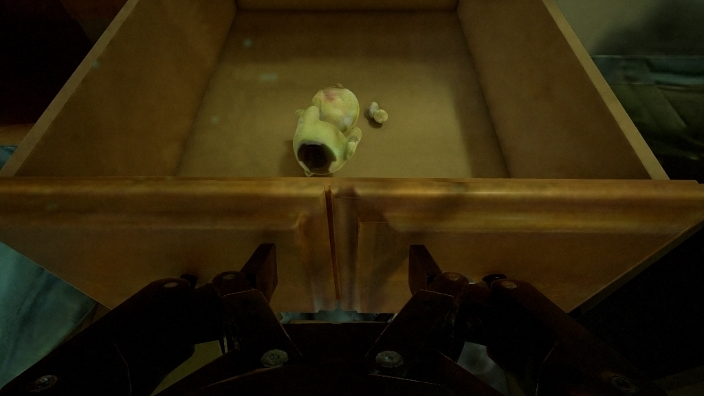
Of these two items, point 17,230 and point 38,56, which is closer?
point 17,230

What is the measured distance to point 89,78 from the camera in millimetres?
226

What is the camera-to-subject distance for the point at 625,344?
0.42m

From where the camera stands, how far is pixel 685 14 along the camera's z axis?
0.95 meters

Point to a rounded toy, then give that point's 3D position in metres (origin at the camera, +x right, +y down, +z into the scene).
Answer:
[326,111], at (-0.020, -0.069, 0.289)

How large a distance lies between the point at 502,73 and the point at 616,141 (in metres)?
0.18

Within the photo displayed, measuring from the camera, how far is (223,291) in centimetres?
11.8

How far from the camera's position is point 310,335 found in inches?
3.91

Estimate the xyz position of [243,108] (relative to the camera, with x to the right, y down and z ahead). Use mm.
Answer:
(-116, -96, 388)

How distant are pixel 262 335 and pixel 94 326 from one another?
0.05 metres

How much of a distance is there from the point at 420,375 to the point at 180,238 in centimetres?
13.6

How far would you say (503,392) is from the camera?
60.3 centimetres

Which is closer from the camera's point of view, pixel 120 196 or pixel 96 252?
pixel 120 196

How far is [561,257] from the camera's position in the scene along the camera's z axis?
187mm

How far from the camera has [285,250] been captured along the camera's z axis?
18.4 cm

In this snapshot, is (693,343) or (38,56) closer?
(693,343)

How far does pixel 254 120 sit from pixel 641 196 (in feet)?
1.06

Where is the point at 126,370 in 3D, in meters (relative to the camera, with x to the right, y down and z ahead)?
(-0.051, 0.040, 0.083)
